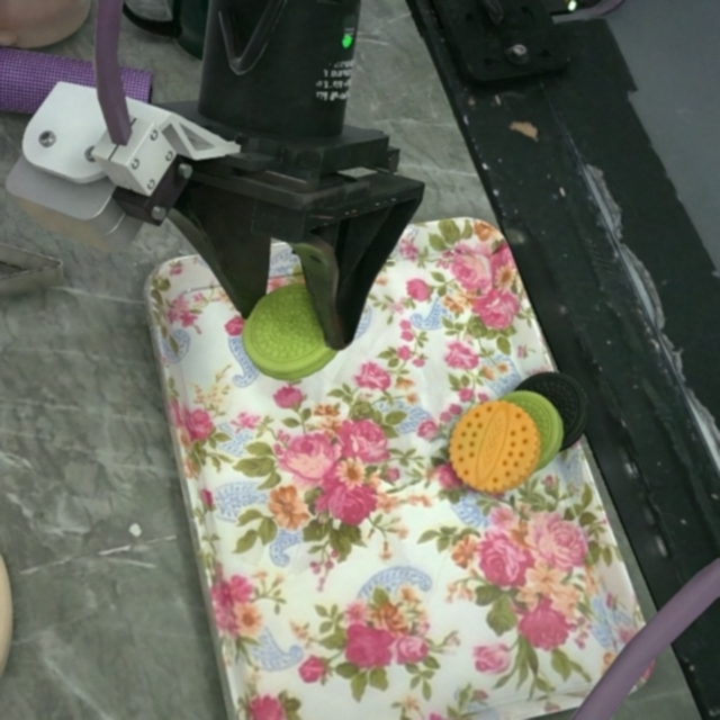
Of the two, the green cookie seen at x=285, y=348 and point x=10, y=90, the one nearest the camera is the green cookie seen at x=285, y=348.
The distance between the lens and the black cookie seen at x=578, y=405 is 29 inches.
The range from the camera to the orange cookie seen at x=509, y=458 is 28 inches.
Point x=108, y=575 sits 27 inches from the camera.
